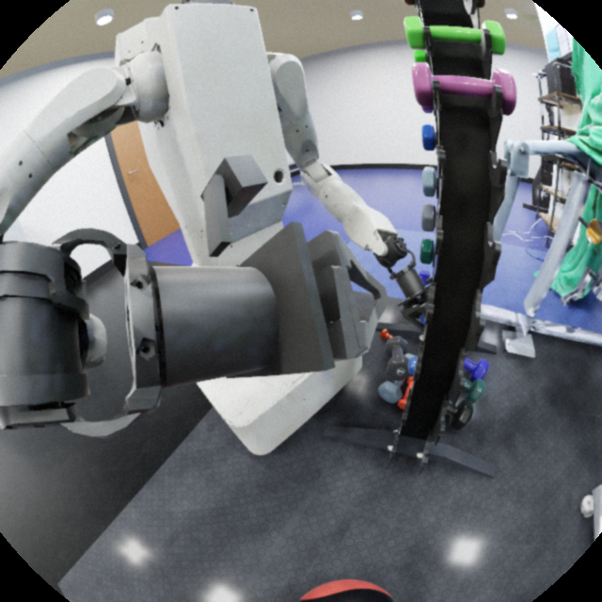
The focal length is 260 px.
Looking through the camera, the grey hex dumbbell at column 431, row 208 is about 64.8 centimeters away.
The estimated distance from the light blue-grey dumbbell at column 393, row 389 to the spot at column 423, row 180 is 62.4 centimeters.
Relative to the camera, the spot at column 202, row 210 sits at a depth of 42.9 centimeters.
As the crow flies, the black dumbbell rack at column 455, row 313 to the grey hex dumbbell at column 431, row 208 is 35.4 centimeters.
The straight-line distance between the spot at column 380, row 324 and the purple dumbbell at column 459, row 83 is 97.1 centimeters.
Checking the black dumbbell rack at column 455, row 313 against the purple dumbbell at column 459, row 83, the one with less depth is the purple dumbbell.
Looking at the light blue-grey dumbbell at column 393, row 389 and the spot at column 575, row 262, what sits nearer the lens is the light blue-grey dumbbell at column 393, row 389.
